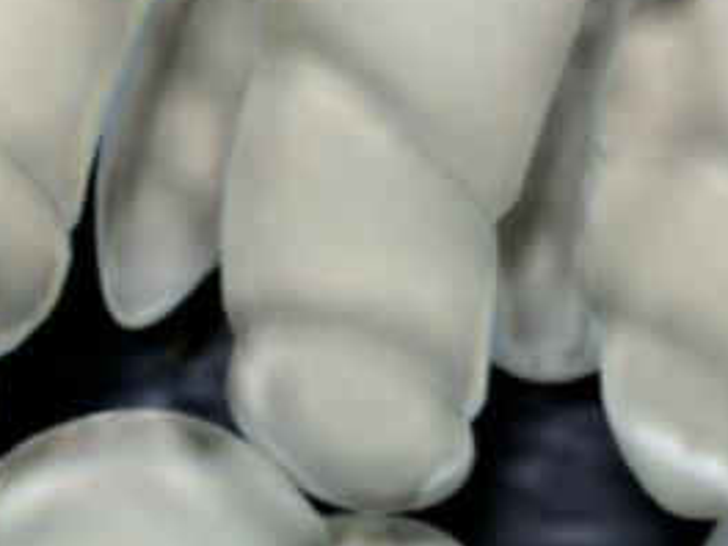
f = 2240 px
Along the camera's viewing axis, the spot at pixel (97, 544) is 140mm out.
The distance from the camera to the spot at pixel (315, 111) comes out to 154mm.
Looking at the spot at pixel (277, 470) and the spot at pixel (136, 205), the camera sits closer to the spot at pixel (277, 470).
The range from the camera to the spot at pixel (445, 351) is 151mm.
The spot at pixel (117, 260) sits 173mm from the camera.
